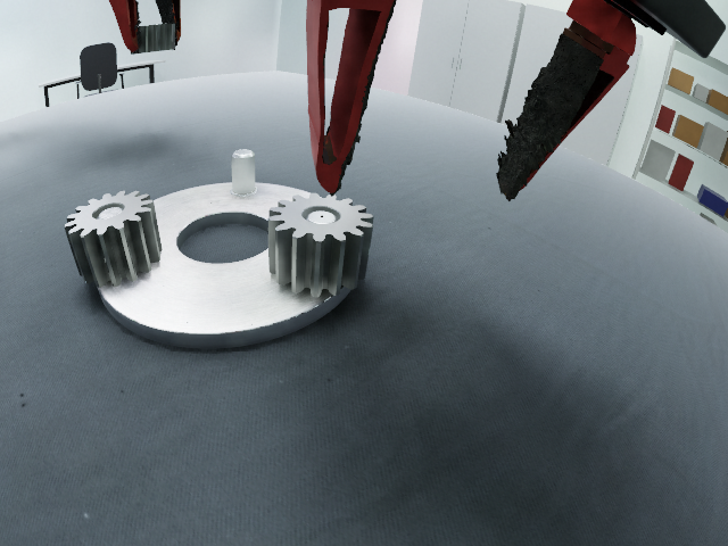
The actual distance between the silver carrier plate at pixel <248, 296> and the steel gear at pixel <92, 250> is close to 6.8 cm.
Between the steel gear at pixel <92, 250> and the point at <73, 193>, the one that lies farther from the camera is the point at <73, 193>.
Of the pair the silver carrier plate at pixel <248, 296> and the point at <380, 35>, the one farther out is the silver carrier plate at pixel <248, 296>.
